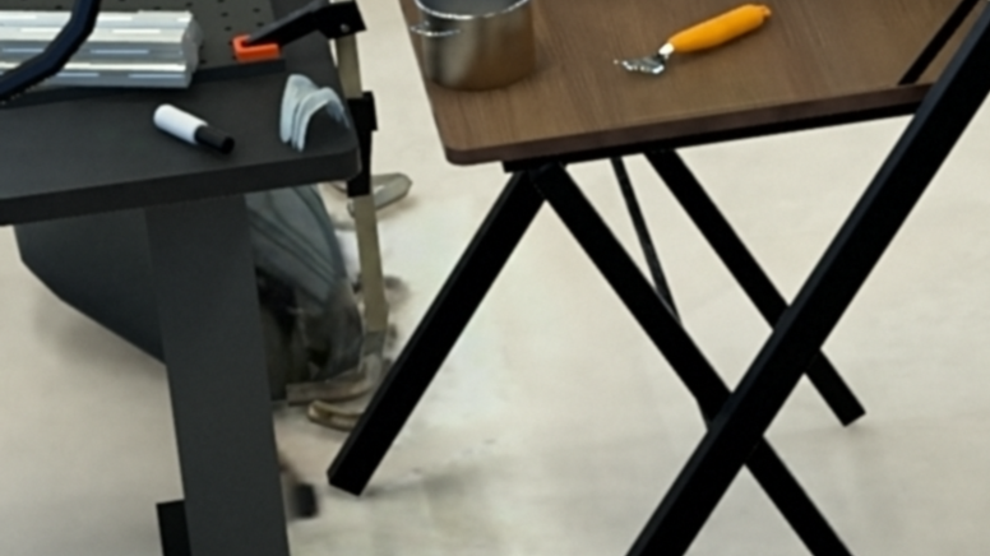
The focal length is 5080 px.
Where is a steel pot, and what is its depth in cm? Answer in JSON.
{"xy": [496, 32], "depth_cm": 392.4}
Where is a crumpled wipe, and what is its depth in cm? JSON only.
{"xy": [292, 112], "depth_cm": 382.4}
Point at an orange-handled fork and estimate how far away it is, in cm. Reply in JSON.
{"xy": [752, 19], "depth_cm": 399.6}
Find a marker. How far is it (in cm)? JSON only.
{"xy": [172, 117], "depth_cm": 384.6}
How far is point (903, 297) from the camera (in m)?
4.995
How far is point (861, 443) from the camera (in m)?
4.761
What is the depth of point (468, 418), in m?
4.851
